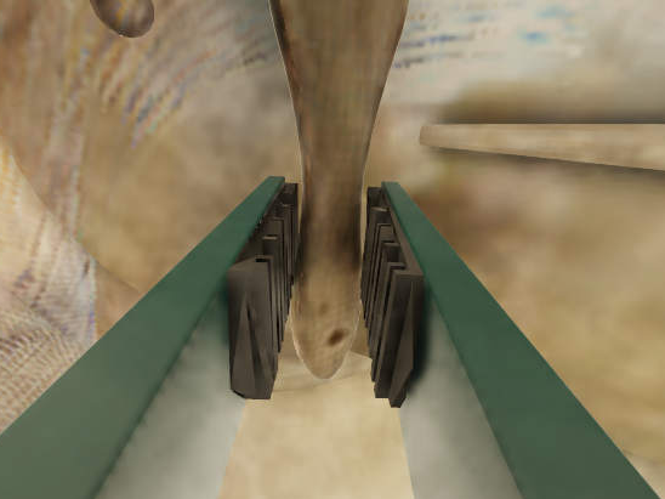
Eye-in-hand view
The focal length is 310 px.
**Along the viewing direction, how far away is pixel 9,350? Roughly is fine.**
0.10 m

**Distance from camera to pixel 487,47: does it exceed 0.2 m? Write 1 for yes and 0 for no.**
0

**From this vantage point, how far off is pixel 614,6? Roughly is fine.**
0.07 m

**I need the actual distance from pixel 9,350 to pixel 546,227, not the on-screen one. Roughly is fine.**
0.17 m

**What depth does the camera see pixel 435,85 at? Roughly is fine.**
0.09 m

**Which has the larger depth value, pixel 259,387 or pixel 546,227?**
Pixel 546,227

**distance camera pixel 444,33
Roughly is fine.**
0.09 m

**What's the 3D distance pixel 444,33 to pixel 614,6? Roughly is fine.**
0.04 m

